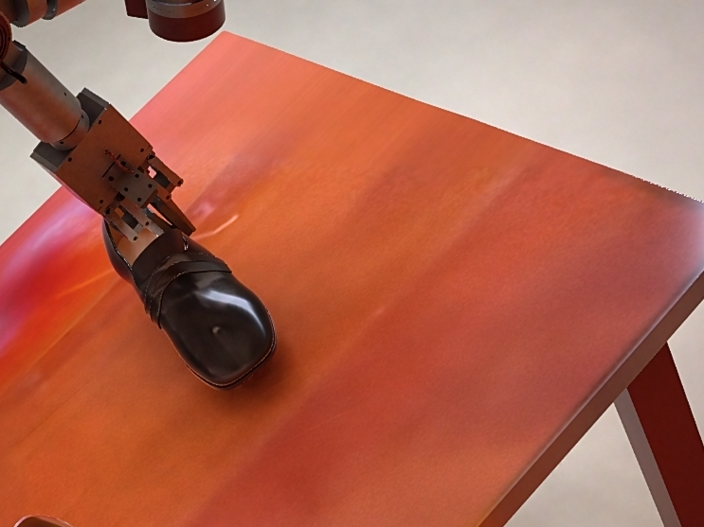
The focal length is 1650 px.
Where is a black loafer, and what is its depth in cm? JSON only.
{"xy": [197, 302], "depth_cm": 158.2}
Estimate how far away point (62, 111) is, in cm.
143.9
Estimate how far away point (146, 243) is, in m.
1.699
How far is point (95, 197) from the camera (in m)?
1.526
